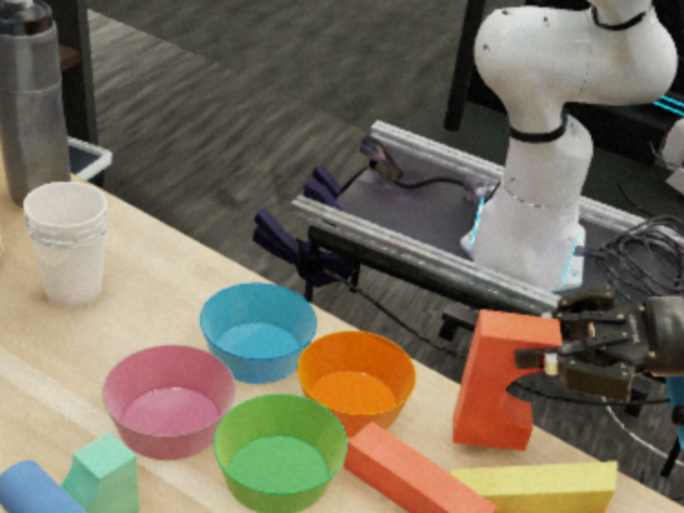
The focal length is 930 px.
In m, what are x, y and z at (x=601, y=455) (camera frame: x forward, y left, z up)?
(2.222, -0.643, -0.495)

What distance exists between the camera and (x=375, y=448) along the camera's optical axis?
2.852 feet

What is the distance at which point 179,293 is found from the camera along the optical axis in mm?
1075

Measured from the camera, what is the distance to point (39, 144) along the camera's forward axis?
1.113 meters

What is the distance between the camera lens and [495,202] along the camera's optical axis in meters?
1.278

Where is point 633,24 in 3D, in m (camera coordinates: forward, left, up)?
(1.042, -0.336, 0.267)

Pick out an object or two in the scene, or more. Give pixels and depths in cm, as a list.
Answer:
- red block (482, 426): 90.1 cm
- green bowl (270, 432): 91.5 cm

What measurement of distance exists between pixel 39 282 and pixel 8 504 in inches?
13.93

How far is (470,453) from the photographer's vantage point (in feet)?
3.029

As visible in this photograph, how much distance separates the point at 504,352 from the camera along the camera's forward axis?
837 millimetres

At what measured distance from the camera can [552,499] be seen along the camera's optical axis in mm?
833

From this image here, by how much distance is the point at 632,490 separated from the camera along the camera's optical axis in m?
0.902

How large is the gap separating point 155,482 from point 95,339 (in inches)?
7.99
